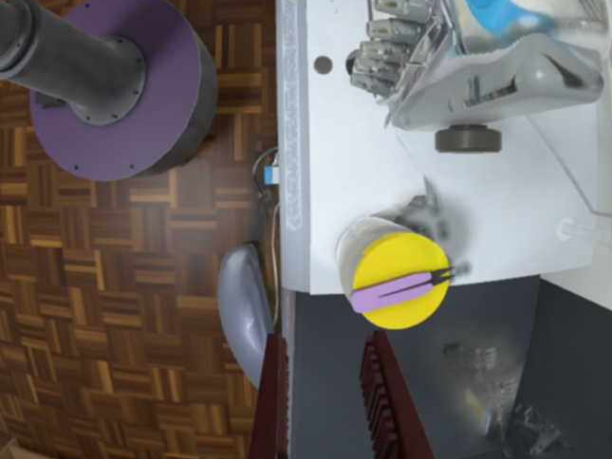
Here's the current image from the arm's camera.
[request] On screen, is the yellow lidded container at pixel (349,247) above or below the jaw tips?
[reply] Above
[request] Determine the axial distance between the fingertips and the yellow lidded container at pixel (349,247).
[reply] 27.0cm
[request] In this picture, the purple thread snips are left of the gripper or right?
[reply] Right
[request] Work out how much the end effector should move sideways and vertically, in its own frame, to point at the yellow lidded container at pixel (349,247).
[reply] Right: 5.6cm, down: 11.1cm
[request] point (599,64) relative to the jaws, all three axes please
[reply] Right: 19.2cm, up: 10.9cm, forward: 10.2cm
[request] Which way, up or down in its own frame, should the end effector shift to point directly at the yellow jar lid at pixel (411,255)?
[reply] Down
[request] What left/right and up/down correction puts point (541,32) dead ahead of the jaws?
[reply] Right: 14.0cm, up: 12.1cm
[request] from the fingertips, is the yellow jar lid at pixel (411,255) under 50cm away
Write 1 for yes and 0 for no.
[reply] 1
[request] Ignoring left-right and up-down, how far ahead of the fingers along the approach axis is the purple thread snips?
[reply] 21.1cm
